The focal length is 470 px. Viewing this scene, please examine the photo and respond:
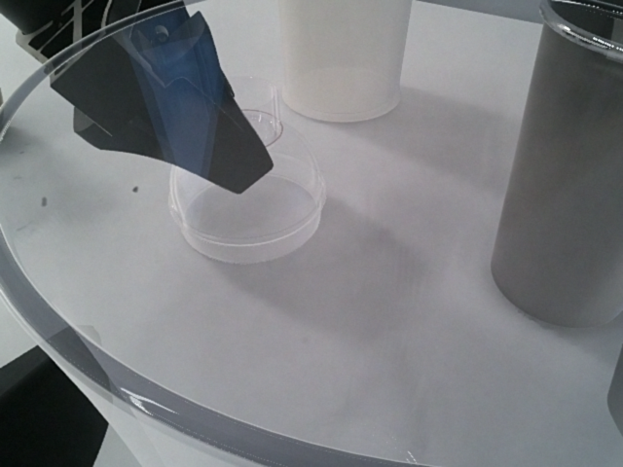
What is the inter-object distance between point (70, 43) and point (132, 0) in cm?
2.4

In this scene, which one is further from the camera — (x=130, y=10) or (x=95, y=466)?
(x=95, y=466)

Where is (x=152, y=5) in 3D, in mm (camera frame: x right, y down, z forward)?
(-73, -105, 214)

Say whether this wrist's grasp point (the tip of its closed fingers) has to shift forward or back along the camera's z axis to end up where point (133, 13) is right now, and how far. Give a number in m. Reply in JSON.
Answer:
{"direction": "forward", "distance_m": 0.038}

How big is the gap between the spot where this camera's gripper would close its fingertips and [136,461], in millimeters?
122

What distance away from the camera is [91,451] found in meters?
0.084

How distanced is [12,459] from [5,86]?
43.3cm

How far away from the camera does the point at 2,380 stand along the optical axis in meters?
0.068

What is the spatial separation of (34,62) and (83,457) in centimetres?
46.2

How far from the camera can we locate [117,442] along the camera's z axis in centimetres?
17.6

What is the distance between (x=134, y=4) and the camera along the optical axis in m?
0.132

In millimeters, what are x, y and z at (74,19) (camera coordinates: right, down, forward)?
(-69, -62, 135)

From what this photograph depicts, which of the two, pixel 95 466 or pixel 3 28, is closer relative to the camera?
pixel 95 466

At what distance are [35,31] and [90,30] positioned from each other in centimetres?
4.3

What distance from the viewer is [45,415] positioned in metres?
0.071

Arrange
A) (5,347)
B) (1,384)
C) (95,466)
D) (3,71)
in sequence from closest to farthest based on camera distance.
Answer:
(1,384) → (95,466) → (5,347) → (3,71)

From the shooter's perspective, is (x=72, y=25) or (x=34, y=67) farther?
(x=34, y=67)

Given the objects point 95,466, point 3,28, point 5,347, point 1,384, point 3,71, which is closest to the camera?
point 1,384

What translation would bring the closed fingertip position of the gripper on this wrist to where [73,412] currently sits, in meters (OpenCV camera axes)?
(-0.050, 0.004, -0.013)

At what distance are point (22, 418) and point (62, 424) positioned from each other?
1.1 centimetres

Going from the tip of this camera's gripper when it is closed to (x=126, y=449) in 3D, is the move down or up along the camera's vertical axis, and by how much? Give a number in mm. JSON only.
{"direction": "down", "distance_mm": 55}

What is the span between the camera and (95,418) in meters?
0.086

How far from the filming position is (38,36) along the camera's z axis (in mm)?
153

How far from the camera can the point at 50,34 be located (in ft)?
0.498

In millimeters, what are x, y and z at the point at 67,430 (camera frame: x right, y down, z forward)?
(-40, 32, 77)

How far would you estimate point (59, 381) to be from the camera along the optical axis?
74mm
